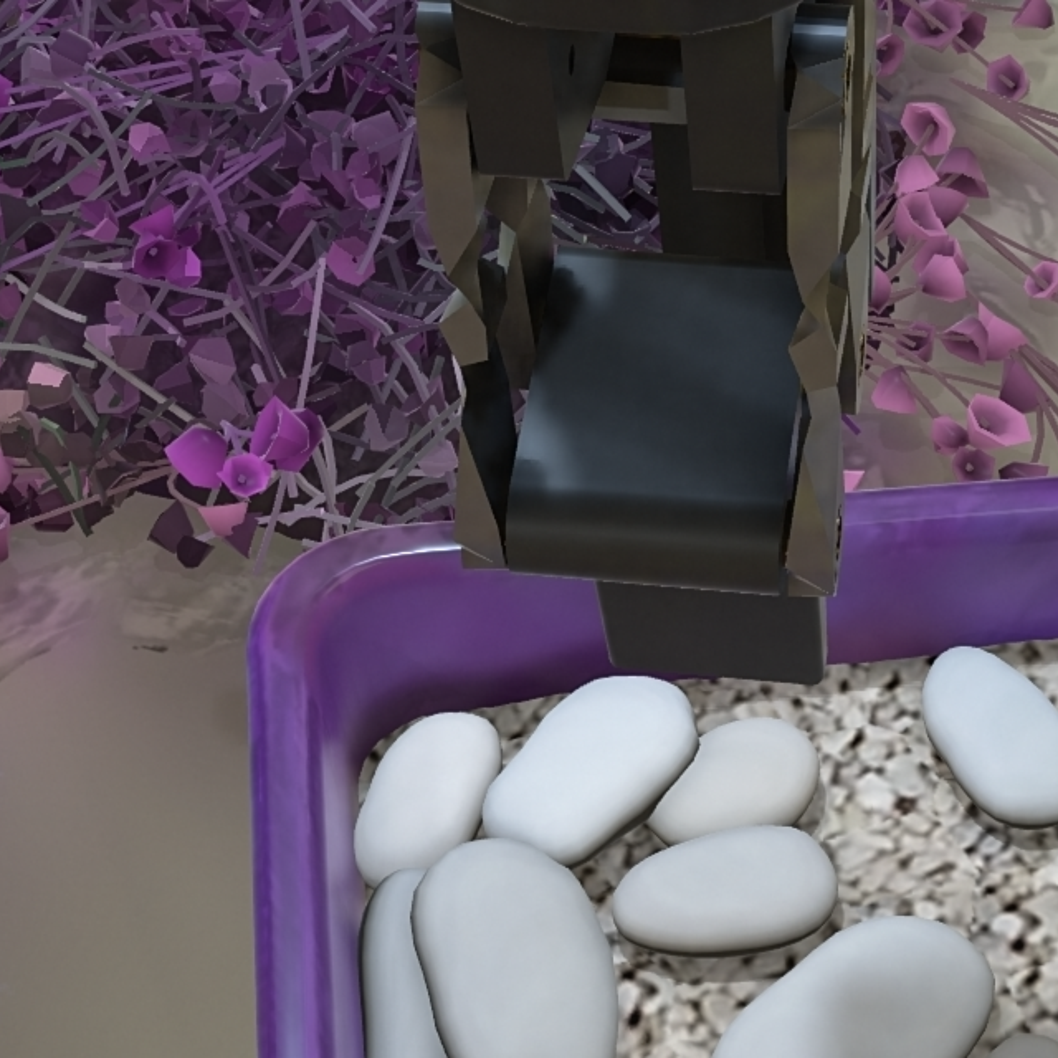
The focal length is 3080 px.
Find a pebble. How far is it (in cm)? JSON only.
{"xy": [552, 982], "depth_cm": 43.4}
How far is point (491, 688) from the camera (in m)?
0.474
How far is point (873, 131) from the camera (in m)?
0.337
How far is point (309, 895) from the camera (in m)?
0.417
